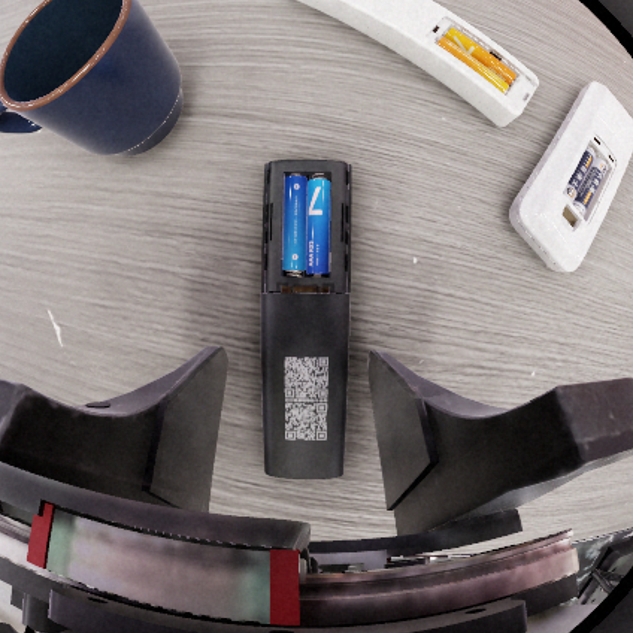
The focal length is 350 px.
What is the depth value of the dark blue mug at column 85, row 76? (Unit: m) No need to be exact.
0.08 m.
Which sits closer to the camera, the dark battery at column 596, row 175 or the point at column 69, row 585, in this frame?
The point at column 69, row 585.
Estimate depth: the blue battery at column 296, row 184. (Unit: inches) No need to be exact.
6 in.
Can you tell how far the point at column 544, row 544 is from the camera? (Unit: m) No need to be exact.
0.03 m.
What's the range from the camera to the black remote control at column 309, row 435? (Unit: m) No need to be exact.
0.16 m.
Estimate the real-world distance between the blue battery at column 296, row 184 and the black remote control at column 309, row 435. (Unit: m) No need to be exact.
0.11 m.
